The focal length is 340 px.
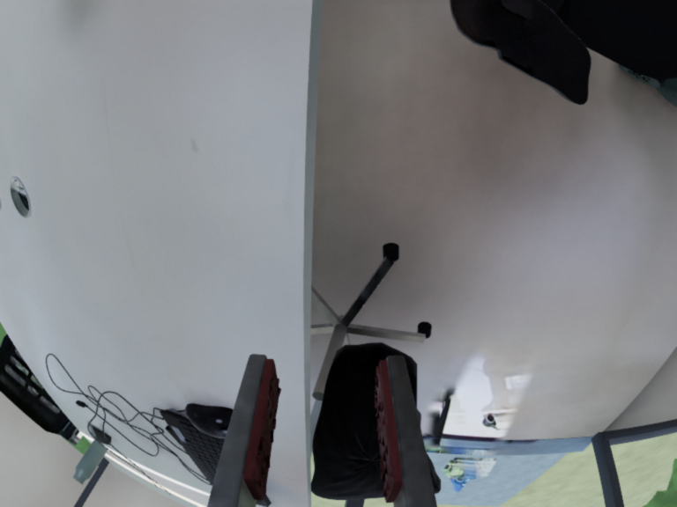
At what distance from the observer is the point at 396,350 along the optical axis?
2.103 feet

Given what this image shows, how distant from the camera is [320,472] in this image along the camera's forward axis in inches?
37.53

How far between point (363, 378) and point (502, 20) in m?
0.63

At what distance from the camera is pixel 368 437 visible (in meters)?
0.76

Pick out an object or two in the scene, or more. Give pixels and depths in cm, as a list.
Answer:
- grey-green water bottle [86,468]: 82.5 cm

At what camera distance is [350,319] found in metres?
1.12

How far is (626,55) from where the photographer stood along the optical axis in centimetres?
31.2

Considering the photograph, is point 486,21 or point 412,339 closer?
point 486,21

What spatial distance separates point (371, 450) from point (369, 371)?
0.33 meters

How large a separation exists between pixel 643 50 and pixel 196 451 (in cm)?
102.4

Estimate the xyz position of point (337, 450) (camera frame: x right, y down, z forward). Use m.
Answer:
(-0.004, 0.543, 0.819)

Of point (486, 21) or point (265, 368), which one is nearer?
point (265, 368)

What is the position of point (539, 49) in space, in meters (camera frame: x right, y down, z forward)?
(0.198, -0.201, 0.247)

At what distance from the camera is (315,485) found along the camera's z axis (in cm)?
104.7

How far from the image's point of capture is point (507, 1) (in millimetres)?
235

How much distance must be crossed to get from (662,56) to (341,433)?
3.376 ft

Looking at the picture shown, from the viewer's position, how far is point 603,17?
284mm
